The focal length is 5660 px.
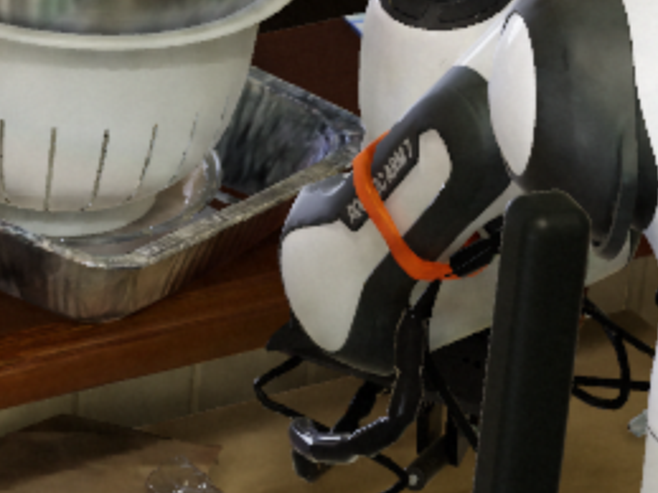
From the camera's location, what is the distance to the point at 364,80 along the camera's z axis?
2810mm

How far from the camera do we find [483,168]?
2.571 meters

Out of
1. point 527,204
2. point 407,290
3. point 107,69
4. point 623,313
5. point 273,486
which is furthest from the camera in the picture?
point 623,313

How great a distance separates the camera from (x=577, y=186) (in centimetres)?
234.5

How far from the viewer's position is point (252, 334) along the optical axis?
3.145 meters

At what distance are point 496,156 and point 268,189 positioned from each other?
570mm

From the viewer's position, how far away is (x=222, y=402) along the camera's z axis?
3413 mm

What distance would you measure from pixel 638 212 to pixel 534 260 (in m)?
0.386

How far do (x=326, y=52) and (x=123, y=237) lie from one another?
0.332 metres

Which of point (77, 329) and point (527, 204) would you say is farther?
point (77, 329)

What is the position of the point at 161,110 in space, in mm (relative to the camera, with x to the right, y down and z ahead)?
(-91, -74, 3076)

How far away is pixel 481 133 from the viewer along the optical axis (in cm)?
256.4

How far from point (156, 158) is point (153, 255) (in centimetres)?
8.0

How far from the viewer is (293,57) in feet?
11.124

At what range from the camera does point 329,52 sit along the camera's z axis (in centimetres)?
340.1

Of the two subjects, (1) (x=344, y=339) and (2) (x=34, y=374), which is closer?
(1) (x=344, y=339)

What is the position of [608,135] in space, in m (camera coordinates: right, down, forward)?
(0.115, -0.046, 2.333)

